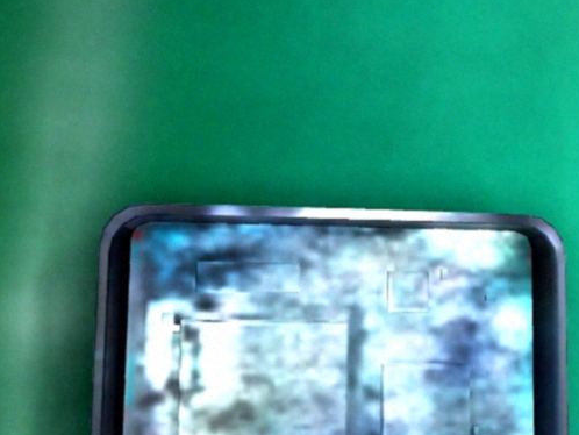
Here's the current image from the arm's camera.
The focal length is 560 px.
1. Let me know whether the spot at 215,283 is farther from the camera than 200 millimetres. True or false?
false
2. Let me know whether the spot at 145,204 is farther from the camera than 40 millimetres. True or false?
true
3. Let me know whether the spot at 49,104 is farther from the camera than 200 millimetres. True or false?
false
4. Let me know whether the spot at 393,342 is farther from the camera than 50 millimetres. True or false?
true
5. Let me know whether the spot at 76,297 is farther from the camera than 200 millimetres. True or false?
false
